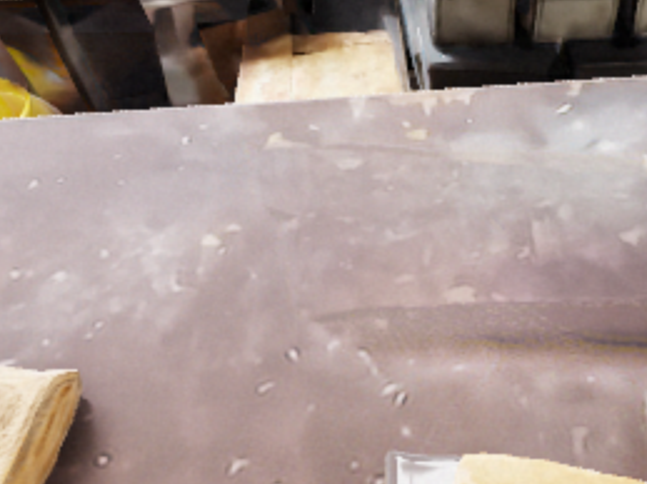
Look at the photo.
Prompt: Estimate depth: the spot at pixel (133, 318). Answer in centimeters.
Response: Approximately 34.1 centimeters.

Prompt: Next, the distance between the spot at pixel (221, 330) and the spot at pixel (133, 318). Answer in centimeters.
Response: Roughly 3.8 centimeters.

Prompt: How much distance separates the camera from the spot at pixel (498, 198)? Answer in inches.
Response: The depth is 14.5 inches.

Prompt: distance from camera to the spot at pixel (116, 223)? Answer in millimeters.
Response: That's 379 millimeters.

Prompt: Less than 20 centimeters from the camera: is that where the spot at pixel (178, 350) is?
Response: No.

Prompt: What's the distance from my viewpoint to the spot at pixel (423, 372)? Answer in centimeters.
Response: The depth is 30.8 centimeters.

